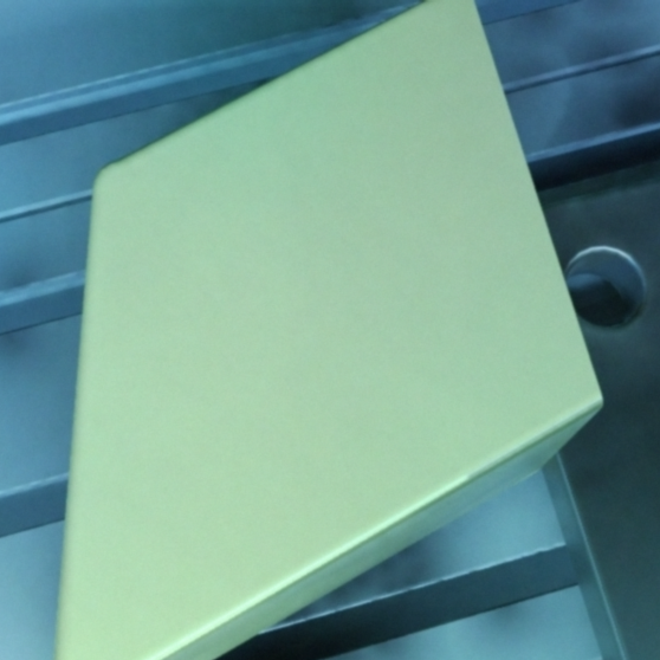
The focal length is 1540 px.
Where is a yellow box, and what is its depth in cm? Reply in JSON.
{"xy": [347, 327], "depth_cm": 25.3}
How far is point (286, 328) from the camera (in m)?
0.252
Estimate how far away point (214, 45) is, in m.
0.331
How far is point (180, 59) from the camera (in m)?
0.329
